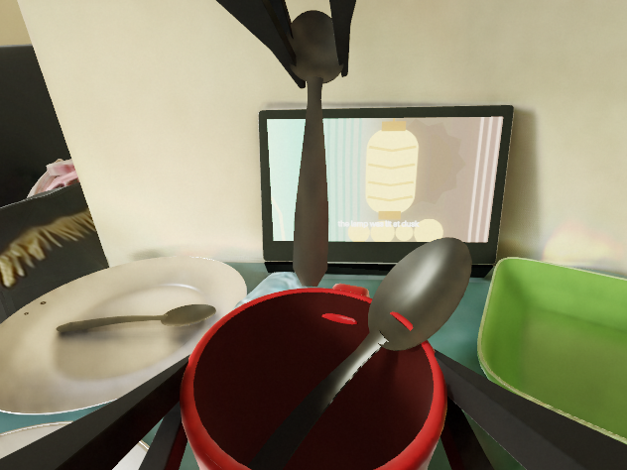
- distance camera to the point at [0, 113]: 718 mm
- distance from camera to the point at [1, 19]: 883 mm
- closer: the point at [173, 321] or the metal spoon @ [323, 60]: the metal spoon @ [323, 60]
